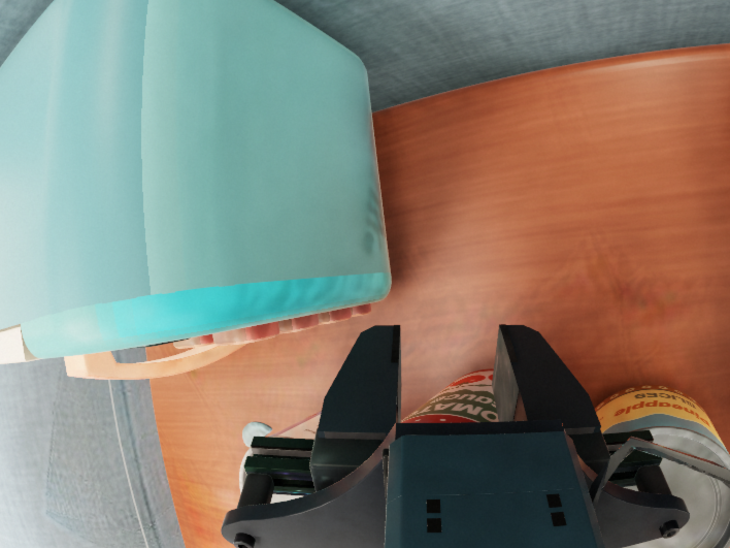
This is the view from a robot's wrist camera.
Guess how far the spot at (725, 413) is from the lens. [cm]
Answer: Roughly 15.2 cm.
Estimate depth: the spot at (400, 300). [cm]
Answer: Roughly 22.3 cm.
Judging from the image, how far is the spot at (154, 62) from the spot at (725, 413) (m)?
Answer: Roughly 0.233 m.
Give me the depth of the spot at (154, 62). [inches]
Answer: Roughly 4.1 in.
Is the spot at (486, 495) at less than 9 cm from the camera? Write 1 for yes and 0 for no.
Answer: 1
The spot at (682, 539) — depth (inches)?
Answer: Roughly 4.6 in.
